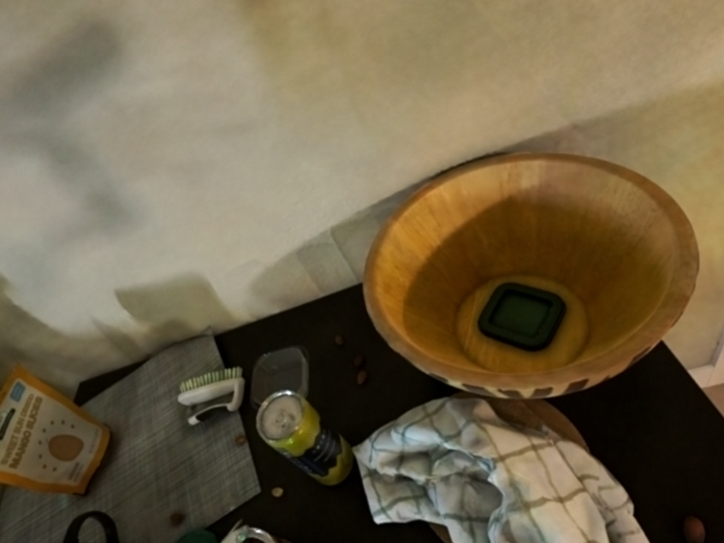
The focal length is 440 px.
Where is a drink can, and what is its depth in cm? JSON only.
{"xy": [305, 439], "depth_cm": 43.7}
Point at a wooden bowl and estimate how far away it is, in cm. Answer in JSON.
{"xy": [583, 223], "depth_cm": 51.0}
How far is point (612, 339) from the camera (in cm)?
43.0
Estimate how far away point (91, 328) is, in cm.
74.7
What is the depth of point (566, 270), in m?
0.542
